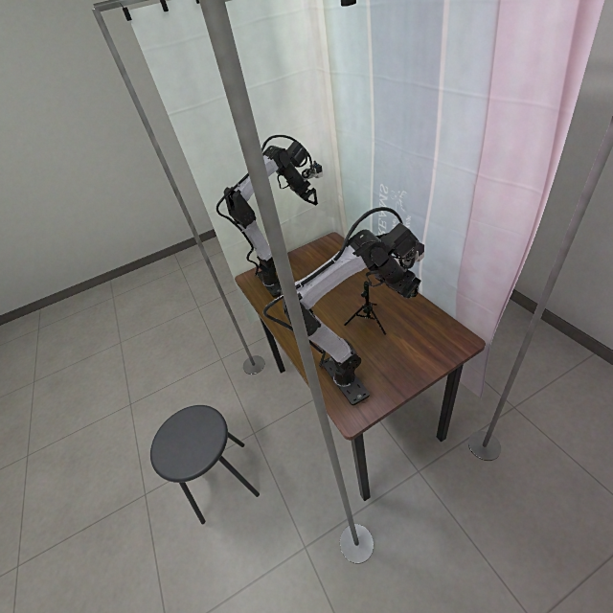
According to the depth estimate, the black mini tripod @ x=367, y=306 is 1.3 m from the camera.
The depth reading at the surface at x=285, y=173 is 1.4 m.
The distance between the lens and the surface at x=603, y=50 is 1.4 m.
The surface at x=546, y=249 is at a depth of 1.9 m.
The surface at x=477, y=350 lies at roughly 1.2 m from the camera.
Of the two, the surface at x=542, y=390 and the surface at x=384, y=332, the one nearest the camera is the surface at x=384, y=332.
